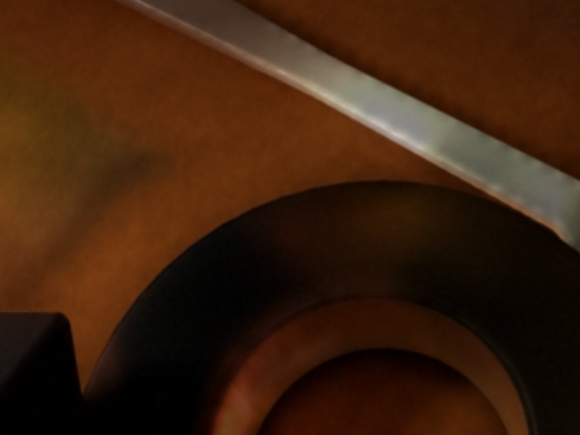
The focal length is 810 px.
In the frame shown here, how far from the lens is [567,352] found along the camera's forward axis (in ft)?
0.28

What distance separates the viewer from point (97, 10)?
0.15 meters

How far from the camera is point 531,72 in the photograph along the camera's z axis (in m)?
0.13

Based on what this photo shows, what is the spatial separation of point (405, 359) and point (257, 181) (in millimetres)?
37

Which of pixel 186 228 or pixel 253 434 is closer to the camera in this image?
pixel 253 434

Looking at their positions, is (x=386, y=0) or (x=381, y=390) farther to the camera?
(x=386, y=0)

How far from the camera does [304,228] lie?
0.10 meters

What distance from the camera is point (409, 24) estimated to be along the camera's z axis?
136mm

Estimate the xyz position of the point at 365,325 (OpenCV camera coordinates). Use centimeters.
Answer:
(0.9, 1.4, 10.1)

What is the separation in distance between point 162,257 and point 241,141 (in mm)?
23

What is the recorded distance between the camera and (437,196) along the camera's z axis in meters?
0.10

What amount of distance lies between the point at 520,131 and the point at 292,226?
0.145 feet

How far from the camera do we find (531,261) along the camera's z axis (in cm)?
9.1

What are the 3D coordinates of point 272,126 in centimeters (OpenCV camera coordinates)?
(-0.3, -1.4, 13.1)

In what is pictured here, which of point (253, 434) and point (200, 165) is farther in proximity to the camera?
point (200, 165)

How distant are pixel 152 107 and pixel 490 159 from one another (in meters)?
0.06

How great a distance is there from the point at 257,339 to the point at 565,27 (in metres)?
0.08

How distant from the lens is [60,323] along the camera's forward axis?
84mm

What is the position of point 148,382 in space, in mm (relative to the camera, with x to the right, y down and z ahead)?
(-16, 18, 92)

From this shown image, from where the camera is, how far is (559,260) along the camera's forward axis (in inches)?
3.54
